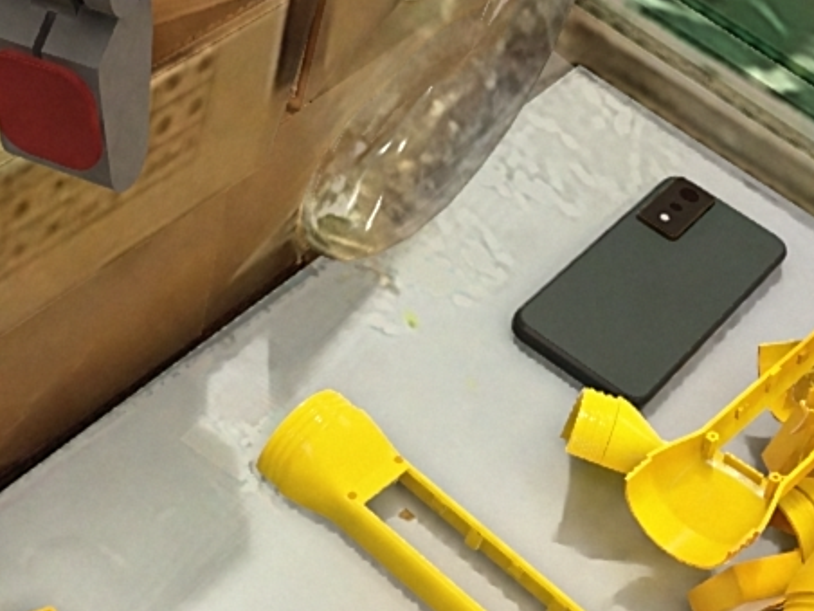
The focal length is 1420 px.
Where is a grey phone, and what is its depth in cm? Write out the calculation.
Position in the image: (661, 314)
Edge pixels: (596, 238), (707, 343)
Span in the image = √((707 - 596)² + (343 - 238)²) = 153 px
Actual span ≈ 7.7 cm
Depth = focal length · actual span / span in the image = 1420 · 7.7 / 153 = 71.5 cm
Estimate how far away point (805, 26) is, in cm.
76.3
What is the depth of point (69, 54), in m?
0.340
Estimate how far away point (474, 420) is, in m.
0.628
